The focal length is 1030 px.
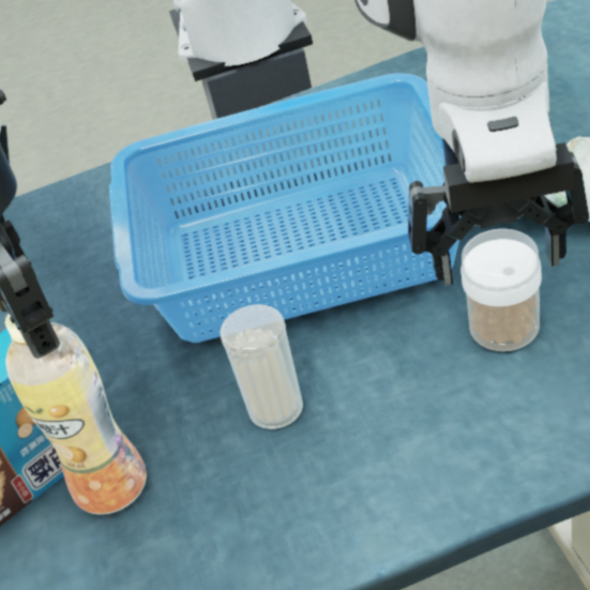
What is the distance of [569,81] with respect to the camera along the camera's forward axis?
1251 millimetres

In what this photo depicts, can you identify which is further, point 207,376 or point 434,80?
point 207,376

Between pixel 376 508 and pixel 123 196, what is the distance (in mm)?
428

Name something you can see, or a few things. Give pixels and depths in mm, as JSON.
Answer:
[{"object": "basket", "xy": [160, 269], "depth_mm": 1080}, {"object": "drink bottle", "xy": [62, 389], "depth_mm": 790}]

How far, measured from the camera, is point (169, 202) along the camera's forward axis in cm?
116.3

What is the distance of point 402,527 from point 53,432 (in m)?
0.293

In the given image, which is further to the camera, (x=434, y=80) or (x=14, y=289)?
(x=434, y=80)

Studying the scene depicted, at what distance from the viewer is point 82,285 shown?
3.749 ft

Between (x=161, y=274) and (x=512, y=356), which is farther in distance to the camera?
(x=161, y=274)

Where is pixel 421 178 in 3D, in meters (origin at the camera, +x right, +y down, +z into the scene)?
(0.135, -0.125, 1.121)

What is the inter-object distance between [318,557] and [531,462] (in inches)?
7.62

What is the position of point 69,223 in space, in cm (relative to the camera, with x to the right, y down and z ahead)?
(-27.2, -8.6, 123.5)

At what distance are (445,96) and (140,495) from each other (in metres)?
0.430

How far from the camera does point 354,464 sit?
0.891 meters

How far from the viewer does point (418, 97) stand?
1.105 m

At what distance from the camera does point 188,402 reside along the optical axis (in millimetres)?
982

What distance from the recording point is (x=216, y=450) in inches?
36.66

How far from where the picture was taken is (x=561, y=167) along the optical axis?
2.491 ft
